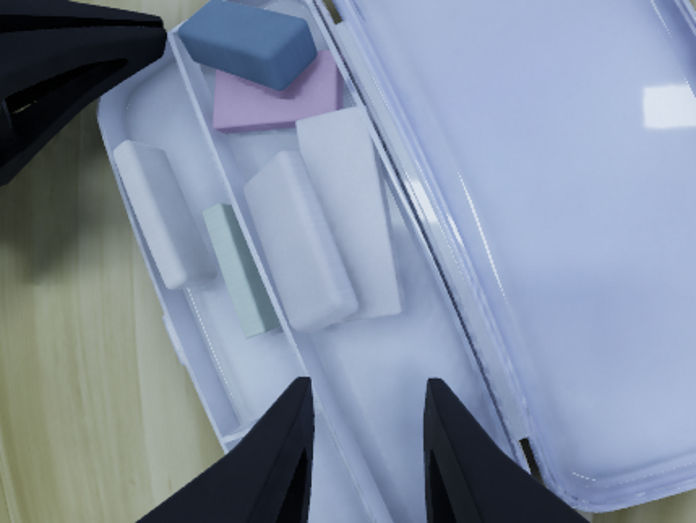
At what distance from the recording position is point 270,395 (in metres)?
0.17

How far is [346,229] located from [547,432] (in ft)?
0.28

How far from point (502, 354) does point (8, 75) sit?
160mm

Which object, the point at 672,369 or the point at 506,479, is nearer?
the point at 506,479

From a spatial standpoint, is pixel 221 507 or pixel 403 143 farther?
pixel 403 143

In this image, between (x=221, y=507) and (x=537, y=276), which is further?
(x=537, y=276)

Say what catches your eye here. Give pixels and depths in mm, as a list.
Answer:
- blue eraser (231, 49): 146 mm
- white eraser (156, 185): 164 mm

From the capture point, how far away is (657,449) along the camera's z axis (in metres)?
0.13

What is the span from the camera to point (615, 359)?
0.14 m

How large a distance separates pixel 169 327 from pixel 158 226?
34mm

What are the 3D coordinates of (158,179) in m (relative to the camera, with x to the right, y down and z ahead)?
(-0.063, -0.028, 0.167)

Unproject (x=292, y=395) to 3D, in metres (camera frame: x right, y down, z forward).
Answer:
(-0.010, 0.025, 0.095)

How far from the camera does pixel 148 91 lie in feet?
0.60

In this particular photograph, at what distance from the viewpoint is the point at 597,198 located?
0.444ft

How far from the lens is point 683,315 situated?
125mm

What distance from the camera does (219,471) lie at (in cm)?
6.7

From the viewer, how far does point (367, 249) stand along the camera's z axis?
0.504ft

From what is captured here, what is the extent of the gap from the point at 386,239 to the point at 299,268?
2.7 cm
